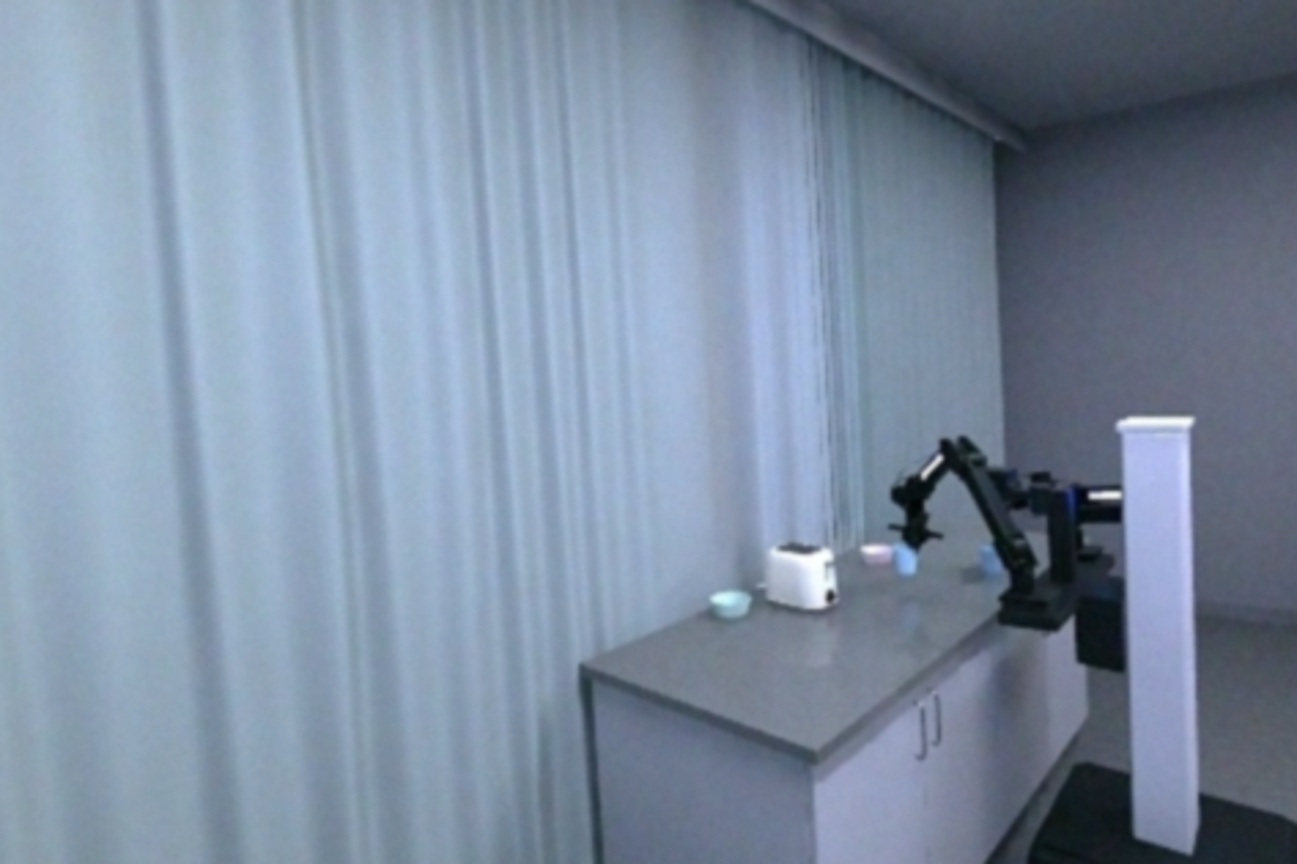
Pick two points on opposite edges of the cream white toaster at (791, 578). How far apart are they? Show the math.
Actual span ≈ 21.5 cm
Endpoints: (765, 578), (836, 578)
Span in pixels = 836 - 765 = 71 px
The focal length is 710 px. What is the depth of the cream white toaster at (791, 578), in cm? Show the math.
Distance = focal length · actual span / span in pixels = 710 · 21.5 / 71 = 215.0 cm
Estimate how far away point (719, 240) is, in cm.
234.7
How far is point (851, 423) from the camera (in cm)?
293.4
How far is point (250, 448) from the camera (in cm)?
135.4
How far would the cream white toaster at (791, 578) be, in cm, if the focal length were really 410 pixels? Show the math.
Distance = focal length · actual span / span in pixels = 410 · 21.5 / 71 = 124.2 cm
